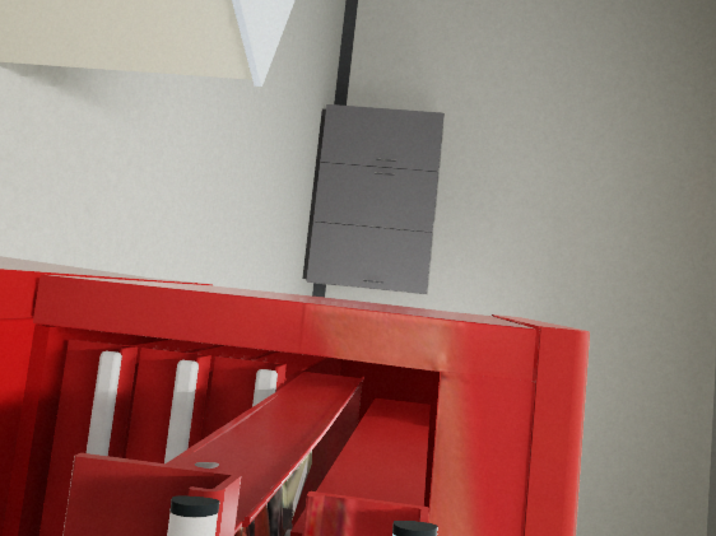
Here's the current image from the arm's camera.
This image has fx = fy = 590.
Tell me the distance between the camera and the surface at (29,256). Report lengths in feet. Round it. Digits only.
=> 5
camera to the surface at (105,194) longer than camera to the surface at (149,208)?
=> Nope.
I'd like to know which is nearer the camera: the surface at (93,378) or the surface at (333,372).
=> surface at (93,378)
Find the distance between the surface at (93,378) and the surface at (120,127). Report lengths in feet. Round it. Digits only.
=> 5
